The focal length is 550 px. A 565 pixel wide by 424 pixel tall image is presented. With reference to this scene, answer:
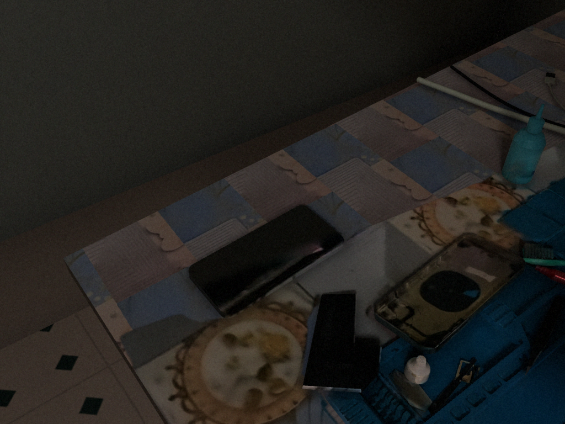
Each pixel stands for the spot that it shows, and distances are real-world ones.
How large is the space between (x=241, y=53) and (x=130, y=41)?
38.7cm

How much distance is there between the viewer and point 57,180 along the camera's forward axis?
164.4 centimetres

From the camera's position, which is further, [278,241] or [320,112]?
[320,112]

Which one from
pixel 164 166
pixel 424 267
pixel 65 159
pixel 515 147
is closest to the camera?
pixel 424 267

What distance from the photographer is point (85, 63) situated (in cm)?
148.6

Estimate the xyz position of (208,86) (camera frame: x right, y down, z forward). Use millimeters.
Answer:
(-241, -408, 1776)

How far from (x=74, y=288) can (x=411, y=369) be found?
4.129ft

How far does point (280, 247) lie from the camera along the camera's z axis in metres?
0.553

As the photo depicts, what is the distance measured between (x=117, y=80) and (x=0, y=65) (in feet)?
1.016

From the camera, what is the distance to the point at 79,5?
4.557ft

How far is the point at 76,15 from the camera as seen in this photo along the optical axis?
1400 millimetres

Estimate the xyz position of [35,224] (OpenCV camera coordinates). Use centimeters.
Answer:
(-76.3, 4.0, 168.7)

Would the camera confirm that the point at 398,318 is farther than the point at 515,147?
No

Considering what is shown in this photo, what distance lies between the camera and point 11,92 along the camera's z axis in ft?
4.635

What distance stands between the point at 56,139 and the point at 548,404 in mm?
1463

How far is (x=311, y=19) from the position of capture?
6.150 ft

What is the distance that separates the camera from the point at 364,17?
2.022 meters
